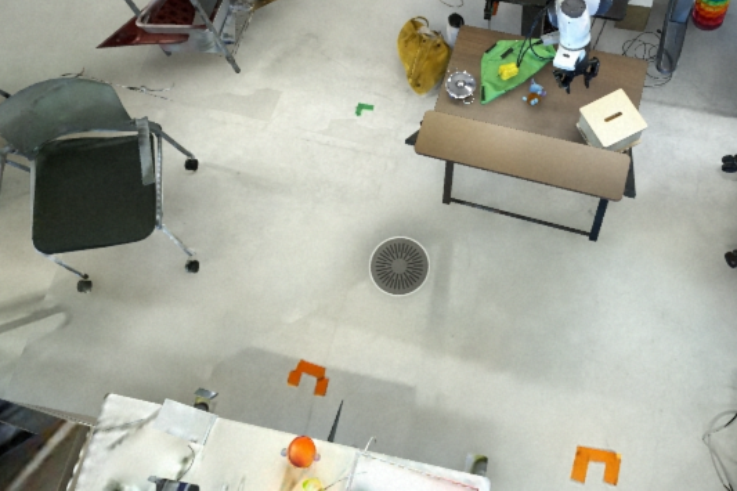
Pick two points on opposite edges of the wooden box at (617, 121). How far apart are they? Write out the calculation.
Actual span ≈ 18.1 cm
Edge pixels: (585, 138), (637, 112)
Span in the image = √((637 − 585)² + (138 − 112)²) = 58 px
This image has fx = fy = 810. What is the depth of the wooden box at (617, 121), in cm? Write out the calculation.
Depth = focal length × actual span ÷ span in the image = 810 × 18.1 ÷ 58 = 252.8 cm
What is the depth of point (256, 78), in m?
3.66
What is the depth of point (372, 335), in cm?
313.5
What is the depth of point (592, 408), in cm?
291.2
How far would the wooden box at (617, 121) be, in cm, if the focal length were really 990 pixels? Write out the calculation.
Depth = focal length × actual span ÷ span in the image = 990 × 18.1 ÷ 58 = 308.9 cm
